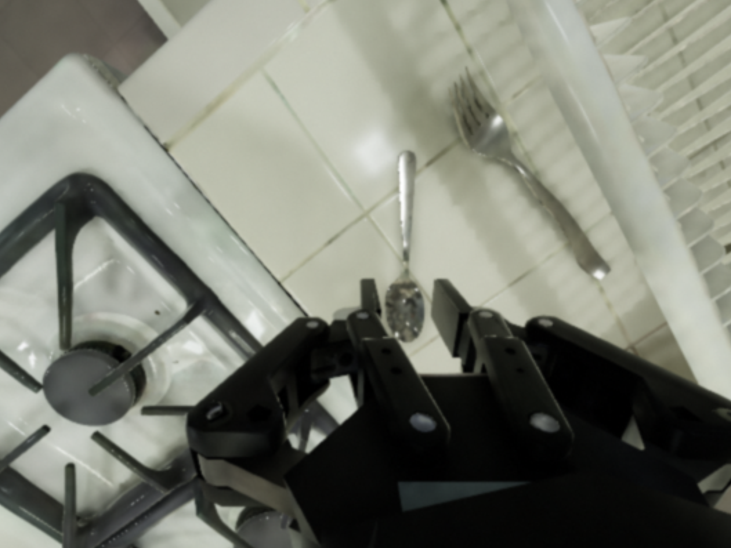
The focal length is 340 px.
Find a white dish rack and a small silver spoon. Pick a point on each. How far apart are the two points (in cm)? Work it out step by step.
White dish rack: at (724, 320), depth ≈ 15.6 cm
Small silver spoon: at (411, 318), depth ≈ 25.8 cm
Offset across the image ≈ 12.1 cm
Depth offset = 25.8 - 15.6 = 10.2 cm
Total distance = √(offset across the image² + depth offset²) = √(12.1² + 10.2²) = 15.8 cm
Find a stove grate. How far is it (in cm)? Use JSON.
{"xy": [72, 202], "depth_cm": 21.0}
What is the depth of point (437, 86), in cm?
22.0
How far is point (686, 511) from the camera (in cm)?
4.0
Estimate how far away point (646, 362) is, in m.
0.097
